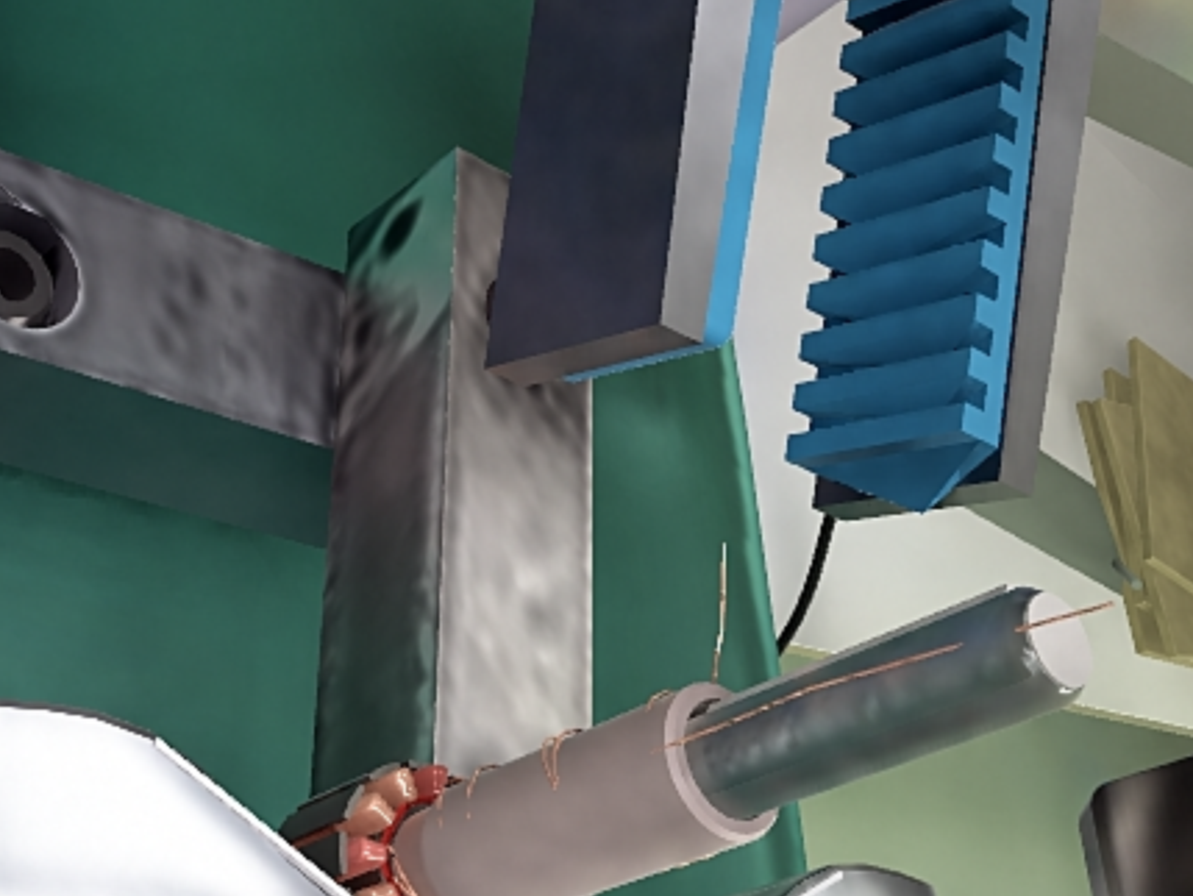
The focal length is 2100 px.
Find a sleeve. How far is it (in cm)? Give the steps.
Pixel: (554, 850)
Edges: (548, 746), (604, 890)
Apparent size = √((604 − 548)² + (890 − 746)²) = 155 px
Real size ≈ 1.1 cm
Distance from the camera = focal length × real size / apparent size = 2100 × 1.1 / 155 = 14.9 cm
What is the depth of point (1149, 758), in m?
1.822
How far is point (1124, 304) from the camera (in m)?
1.840
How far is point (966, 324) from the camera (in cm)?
14.3
